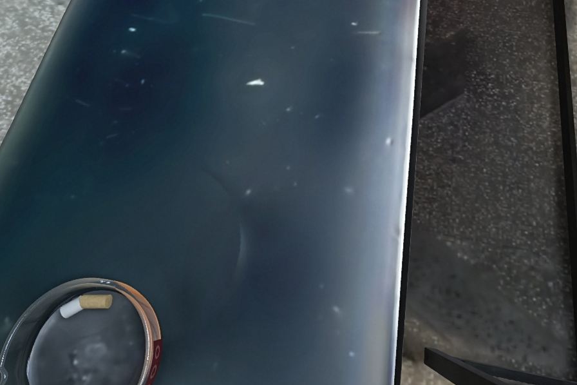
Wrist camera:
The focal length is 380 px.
from the fingertips, is point 157,224 under 20cm away
(yes/no)
no

In a straight line, how far is point 243,59 from the fingertips?
33.8cm

In this picture, how far from the camera is point 302,327?
29.9cm

